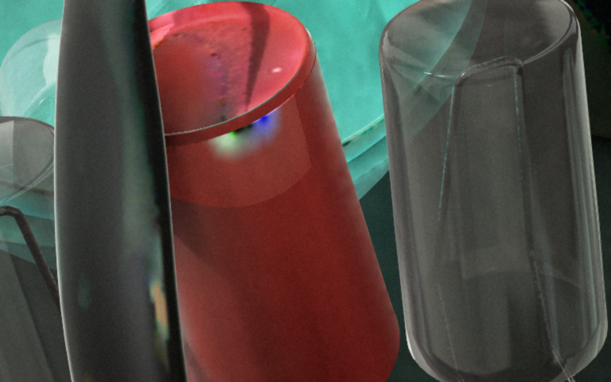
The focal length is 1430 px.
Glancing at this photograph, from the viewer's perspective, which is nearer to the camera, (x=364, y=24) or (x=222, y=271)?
(x=222, y=271)

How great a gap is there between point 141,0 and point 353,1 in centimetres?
22.5

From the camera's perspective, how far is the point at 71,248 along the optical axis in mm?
293

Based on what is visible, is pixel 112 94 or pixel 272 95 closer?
pixel 112 94

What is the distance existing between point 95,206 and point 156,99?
2.7 cm

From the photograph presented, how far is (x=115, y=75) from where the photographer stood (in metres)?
0.305

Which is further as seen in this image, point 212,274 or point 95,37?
point 212,274

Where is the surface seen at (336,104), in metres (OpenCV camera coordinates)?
(0.011, -0.032, 0.522)

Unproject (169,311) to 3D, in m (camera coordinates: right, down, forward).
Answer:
(-0.026, 0.023, 0.274)

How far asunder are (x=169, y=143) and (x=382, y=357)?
9.1cm

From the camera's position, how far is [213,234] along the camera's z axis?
0.329m

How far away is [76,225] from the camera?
294mm

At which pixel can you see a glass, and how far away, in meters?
(473, 220), 0.357 meters

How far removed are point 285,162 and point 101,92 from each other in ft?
0.154

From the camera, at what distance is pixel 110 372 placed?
27.4 centimetres

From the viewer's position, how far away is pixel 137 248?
0.281m

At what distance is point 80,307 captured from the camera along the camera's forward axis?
0.285 metres

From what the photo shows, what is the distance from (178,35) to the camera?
355 millimetres
